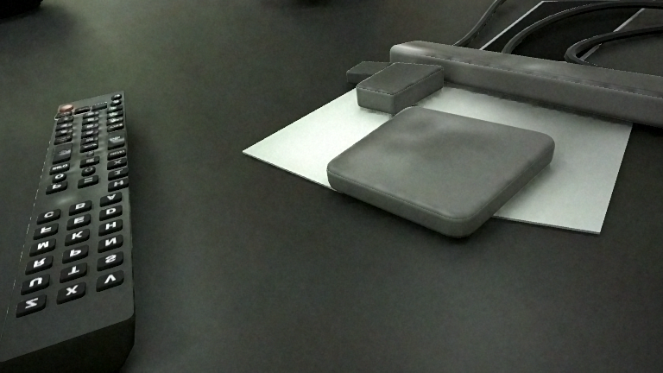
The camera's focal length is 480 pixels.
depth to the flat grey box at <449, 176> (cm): 19.3
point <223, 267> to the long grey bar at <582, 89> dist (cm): 18.9
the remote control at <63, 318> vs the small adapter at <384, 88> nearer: remote control
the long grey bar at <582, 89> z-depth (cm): 23.5
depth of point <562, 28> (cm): 34.6
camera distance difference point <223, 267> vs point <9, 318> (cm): 3.7
